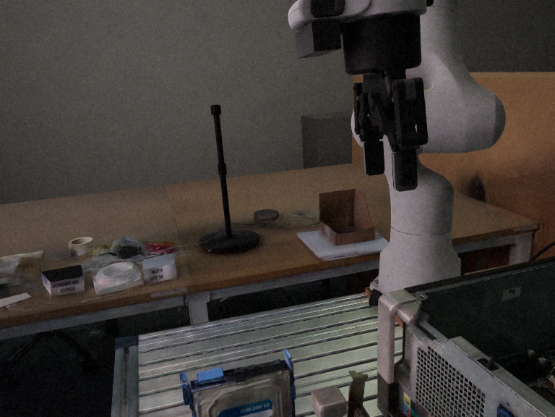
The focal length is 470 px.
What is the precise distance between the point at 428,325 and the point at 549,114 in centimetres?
121.6

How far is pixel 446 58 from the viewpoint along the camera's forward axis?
0.80m

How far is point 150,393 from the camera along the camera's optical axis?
0.72 m

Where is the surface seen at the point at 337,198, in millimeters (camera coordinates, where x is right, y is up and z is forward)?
(193, 32, 1532)

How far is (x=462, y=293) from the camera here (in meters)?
0.64

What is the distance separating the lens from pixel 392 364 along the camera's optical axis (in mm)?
603

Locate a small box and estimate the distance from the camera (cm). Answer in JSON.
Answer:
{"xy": [168, 267], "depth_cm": 127.3}

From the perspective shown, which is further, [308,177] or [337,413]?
[308,177]

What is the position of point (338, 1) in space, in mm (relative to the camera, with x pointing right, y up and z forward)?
(55, 185, 422)

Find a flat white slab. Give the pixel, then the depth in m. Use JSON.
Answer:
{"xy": [336, 252], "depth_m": 1.377}

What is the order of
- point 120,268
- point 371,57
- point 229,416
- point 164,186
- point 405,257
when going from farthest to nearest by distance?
point 164,186
point 120,268
point 405,257
point 229,416
point 371,57

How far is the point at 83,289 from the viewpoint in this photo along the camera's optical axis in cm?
123.5

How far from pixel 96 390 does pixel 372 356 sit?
5.449 feet

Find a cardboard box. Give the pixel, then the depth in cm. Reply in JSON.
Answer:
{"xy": [336, 209], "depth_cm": 154.1}

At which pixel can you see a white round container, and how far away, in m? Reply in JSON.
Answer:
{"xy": [126, 276], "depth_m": 1.234}

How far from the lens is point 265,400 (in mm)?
491

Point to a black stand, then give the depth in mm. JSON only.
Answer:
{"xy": [217, 246], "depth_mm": 1448}

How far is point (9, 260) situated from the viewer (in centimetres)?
143.5

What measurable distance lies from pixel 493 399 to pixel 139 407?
1.574ft

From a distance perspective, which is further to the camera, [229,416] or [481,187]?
[481,187]

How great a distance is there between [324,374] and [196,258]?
0.76m

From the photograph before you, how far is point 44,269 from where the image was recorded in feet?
4.56
